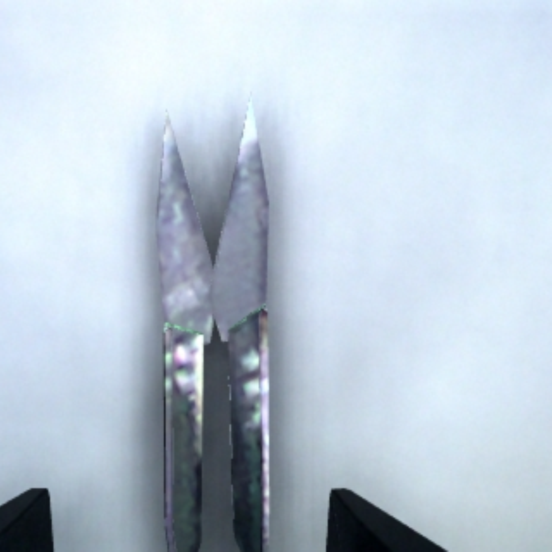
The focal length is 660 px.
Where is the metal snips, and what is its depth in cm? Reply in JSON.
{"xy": [188, 332], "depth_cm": 11.8}
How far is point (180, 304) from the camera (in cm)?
11.9
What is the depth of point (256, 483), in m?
0.12
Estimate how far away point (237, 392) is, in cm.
11.8
